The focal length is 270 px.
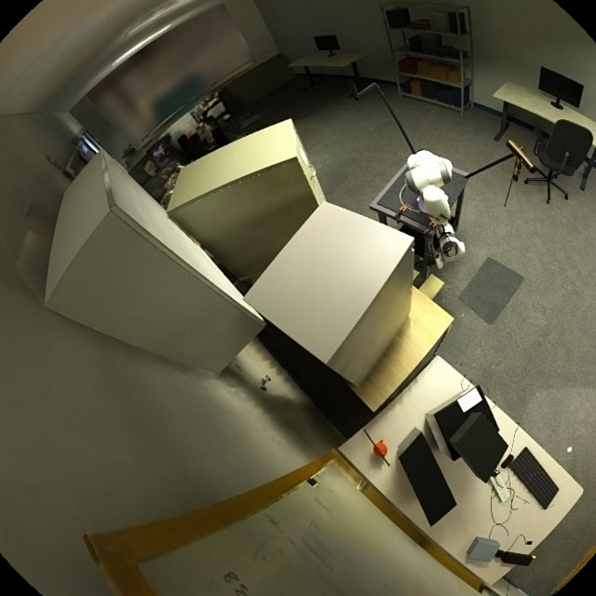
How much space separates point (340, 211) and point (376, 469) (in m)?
1.29

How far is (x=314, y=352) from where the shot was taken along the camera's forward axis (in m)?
0.75

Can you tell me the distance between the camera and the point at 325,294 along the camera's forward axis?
2.649 feet

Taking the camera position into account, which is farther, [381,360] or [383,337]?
[381,360]

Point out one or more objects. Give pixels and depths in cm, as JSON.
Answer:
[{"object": "keyboard", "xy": [531, 472], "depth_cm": 84.5}, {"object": "speaker", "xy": [470, 438], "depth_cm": 72.6}, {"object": "light grey file cabinet", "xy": [344, 300], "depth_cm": 77.9}, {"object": "beige file cabinet", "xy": [242, 204], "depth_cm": 122.7}]

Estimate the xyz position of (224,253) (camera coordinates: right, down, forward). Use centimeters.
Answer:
(-43.7, -26.4, 156.2)

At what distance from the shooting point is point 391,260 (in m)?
0.78

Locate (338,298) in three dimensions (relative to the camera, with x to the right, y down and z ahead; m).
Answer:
(0.119, 0.001, 0.787)

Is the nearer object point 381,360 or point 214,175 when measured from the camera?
point 214,175

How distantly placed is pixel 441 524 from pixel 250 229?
76.18 inches

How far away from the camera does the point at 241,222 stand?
1337 mm

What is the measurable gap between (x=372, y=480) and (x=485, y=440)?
73.9 centimetres

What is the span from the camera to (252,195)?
118.2 centimetres

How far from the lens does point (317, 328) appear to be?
77.3 centimetres

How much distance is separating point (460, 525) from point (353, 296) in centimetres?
141.9

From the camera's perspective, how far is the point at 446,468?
1076 mm

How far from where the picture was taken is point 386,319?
3.215ft
